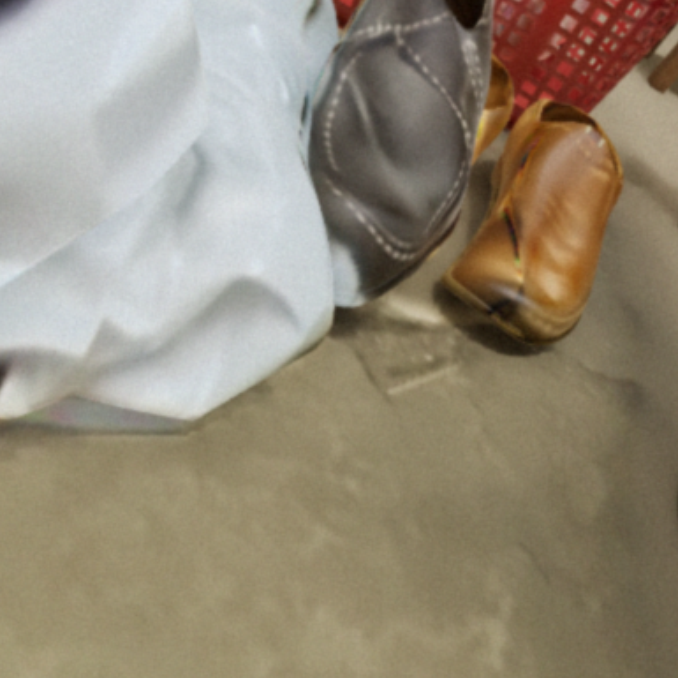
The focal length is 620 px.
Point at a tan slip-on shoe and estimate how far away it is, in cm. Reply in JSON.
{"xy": [552, 263], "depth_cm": 38.0}
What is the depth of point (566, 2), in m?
0.51
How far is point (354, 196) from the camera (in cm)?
25.8
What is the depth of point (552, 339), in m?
0.36
